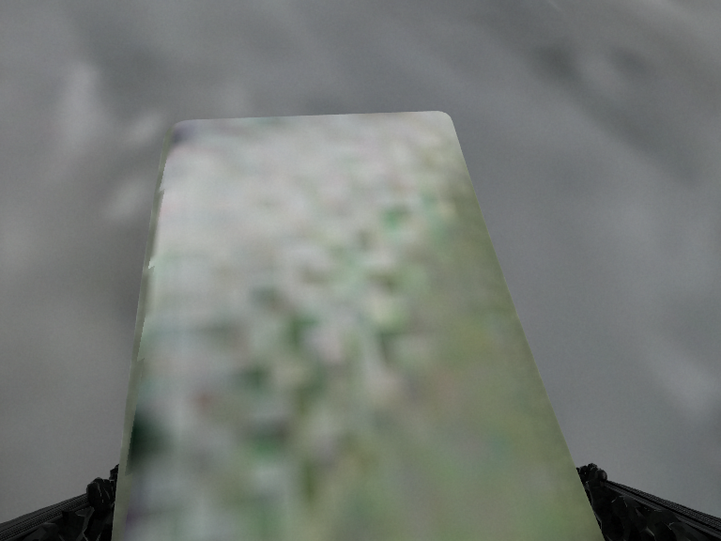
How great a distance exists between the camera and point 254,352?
74 millimetres

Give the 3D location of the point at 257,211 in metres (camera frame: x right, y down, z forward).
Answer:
(-0.018, -0.010, 0.088)

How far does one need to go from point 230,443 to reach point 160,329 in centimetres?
2.0

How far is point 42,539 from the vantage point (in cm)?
5.8

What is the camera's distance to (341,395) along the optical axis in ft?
0.24

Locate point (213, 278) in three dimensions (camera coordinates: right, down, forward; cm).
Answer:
(-2.3, 0.1, 8.0)

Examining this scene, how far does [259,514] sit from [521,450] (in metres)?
0.04

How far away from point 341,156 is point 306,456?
57 mm

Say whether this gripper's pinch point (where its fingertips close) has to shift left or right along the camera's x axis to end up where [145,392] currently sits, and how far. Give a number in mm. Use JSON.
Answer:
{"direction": "left", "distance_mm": 30}

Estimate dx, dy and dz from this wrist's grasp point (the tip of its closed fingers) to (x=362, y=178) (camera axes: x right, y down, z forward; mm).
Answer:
(0, -60, 7)

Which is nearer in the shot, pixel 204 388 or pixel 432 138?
pixel 204 388

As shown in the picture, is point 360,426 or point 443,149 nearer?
point 360,426

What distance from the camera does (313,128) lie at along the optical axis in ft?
0.34

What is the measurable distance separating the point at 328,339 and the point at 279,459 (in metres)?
0.02

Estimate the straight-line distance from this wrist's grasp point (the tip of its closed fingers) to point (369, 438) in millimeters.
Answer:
28

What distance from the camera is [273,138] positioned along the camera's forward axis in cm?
9.9

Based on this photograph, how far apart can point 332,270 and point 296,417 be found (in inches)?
0.99

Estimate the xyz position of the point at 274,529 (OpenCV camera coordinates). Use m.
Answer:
(-0.011, 0.032, 0.062)

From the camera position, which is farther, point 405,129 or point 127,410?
point 405,129

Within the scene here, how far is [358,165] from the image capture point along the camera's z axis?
0.321ft

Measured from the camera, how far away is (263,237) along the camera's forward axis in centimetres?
8.6

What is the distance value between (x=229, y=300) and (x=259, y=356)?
11 millimetres

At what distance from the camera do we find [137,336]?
0.08 metres

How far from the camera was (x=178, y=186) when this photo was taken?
0.293ft
